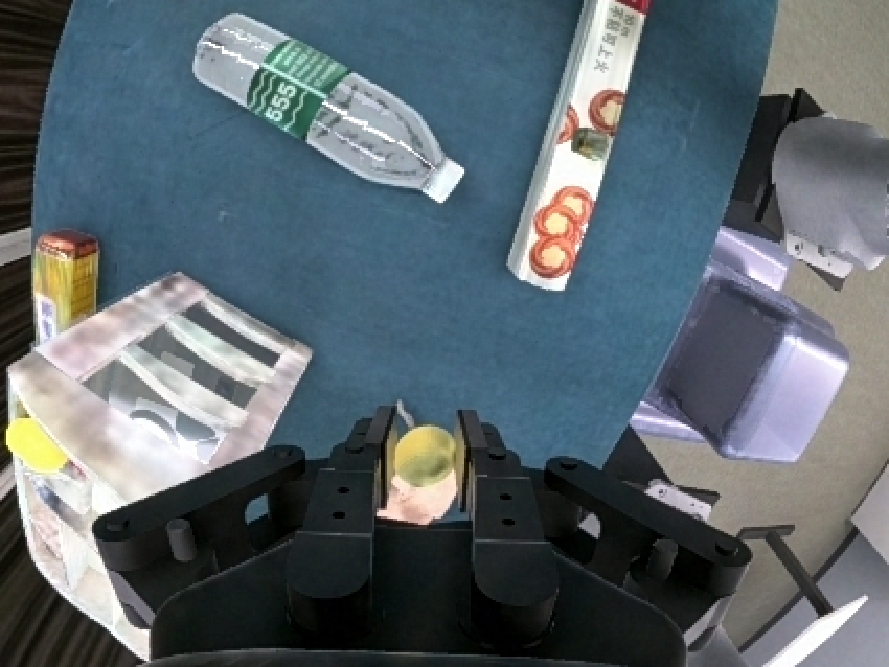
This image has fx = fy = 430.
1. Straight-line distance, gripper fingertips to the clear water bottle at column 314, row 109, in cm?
~22.0cm
